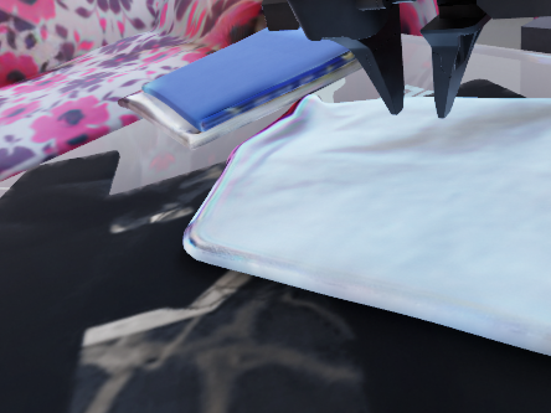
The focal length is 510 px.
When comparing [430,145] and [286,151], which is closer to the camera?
[430,145]

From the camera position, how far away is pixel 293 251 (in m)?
0.334

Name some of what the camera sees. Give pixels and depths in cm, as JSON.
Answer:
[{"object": "folded blue cloth", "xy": [236, 91], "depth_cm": 59.5}]

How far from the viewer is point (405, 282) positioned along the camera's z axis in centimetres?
28.6

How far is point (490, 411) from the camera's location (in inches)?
9.07

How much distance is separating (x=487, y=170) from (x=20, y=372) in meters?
0.335

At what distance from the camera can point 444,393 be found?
0.242 metres

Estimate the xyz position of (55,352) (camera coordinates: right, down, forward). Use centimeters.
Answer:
(-14.5, 9.7, 32.9)

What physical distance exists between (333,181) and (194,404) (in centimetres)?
19.3

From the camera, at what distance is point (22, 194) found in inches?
22.26

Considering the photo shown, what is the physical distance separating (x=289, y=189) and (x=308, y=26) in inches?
5.78

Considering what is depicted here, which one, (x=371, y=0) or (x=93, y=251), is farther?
(x=93, y=251)

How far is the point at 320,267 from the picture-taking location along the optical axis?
315 millimetres

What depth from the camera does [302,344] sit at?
0.942 ft

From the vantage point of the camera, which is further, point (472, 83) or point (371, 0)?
point (472, 83)

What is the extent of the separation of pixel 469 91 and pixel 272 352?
34.0 centimetres

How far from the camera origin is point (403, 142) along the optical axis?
0.410 meters

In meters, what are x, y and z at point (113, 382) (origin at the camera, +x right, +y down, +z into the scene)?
(-0.095, 0.104, 0.296)
